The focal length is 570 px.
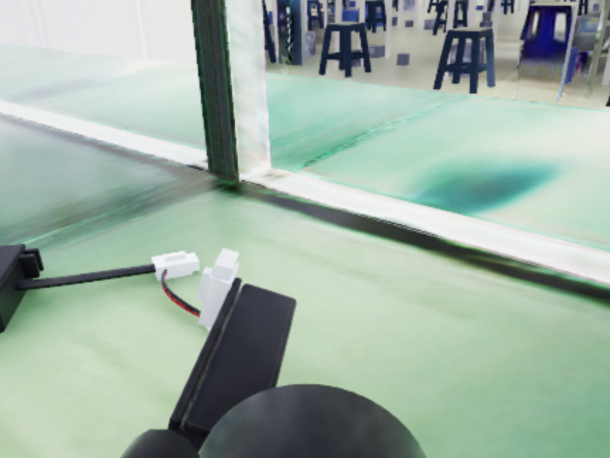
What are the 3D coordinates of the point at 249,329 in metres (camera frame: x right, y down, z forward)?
(-0.017, 0.032, 0.177)

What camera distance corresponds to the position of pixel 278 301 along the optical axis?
19.5cm

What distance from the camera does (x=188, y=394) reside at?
0.144 metres

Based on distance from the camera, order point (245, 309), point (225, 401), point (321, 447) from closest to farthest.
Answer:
point (321, 447)
point (225, 401)
point (245, 309)

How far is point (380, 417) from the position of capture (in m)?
0.115

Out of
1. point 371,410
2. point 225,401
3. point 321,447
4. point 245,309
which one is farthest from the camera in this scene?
point 245,309

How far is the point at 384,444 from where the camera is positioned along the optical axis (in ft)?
0.345

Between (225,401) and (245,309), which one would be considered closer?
(225,401)

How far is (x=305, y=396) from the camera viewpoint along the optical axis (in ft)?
0.380

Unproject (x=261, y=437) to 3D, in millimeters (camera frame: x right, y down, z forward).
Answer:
(-8, 38, 101)

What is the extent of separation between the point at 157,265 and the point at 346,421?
233 millimetres

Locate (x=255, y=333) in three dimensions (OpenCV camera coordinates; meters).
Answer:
(-0.015, 0.033, 0.175)

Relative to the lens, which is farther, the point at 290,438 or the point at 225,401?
the point at 225,401

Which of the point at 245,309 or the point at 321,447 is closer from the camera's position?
the point at 321,447

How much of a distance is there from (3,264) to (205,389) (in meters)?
0.197

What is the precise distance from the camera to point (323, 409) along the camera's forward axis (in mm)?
111

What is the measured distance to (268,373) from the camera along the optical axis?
0.528 ft

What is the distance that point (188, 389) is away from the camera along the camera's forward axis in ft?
0.478

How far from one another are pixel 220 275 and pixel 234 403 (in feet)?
0.183

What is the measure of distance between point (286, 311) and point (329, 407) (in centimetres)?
8.1

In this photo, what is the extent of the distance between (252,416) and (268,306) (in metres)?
0.080

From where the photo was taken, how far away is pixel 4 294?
0.282 metres
